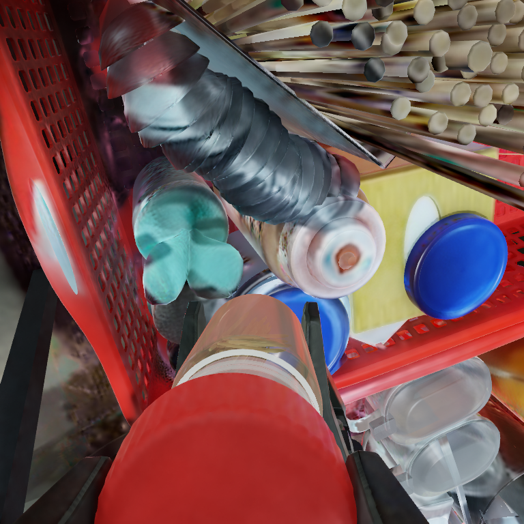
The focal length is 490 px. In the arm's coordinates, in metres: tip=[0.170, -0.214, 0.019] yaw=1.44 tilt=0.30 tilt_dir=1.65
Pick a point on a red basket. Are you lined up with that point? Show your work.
Red basket: pixel (22, 126)
Going straight down, the gripper lands at: (200, 378)
Gap right in the picture: about -0.053 m
Gap up in the picture: about 0.036 m
Picture right, in the arm's axes = (cos(yaw), sin(yaw)) = (cos(1.44), sin(1.44)) = (0.130, 0.991)
Picture up, in the arm's axes = (-sin(yaw), cos(yaw)) = (-0.991, 0.130)
Move = gap right * picture right + gap up * picture up = -0.053 * (0.130, 0.991) + 0.036 * (-0.991, 0.130) = (-0.043, -0.048) m
New position = tip + move = (0.170, -0.214) + (-0.043, -0.048) = (0.127, -0.262) m
Distance to move = sqrt((-0.043)^2 + (-0.048)^2) = 0.064 m
Lined up (within 0.02 m)? 0.064 >= 0.02, so no
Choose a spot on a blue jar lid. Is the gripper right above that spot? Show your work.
Blue jar lid: pixel (465, 266)
Going straight down, the gripper lands at: (200, 378)
Gap right in the picture: about 0.223 m
Gap up in the picture: about -0.075 m (as if seen from straight overhead; perspective puts the point's pixel above the landing spot)
Picture right, in the arm's axes = (cos(yaw), sin(yaw)) = (cos(1.44), sin(1.44)) = (0.130, 0.991)
Picture up, in the arm's axes = (-sin(yaw), cos(yaw)) = (-0.991, 0.130)
Move = gap right * picture right + gap up * picture up = 0.223 * (0.130, 0.991) + (-0.075) * (-0.991, 0.130) = (0.103, 0.211) m
New position = tip + move = (0.170, -0.214) + (0.103, 0.211) = (0.273, -0.003) m
Distance to move = sqrt(0.103^2 + 0.211^2) = 0.235 m
Lined up (within 0.02 m)? 0.235 >= 0.02, so no
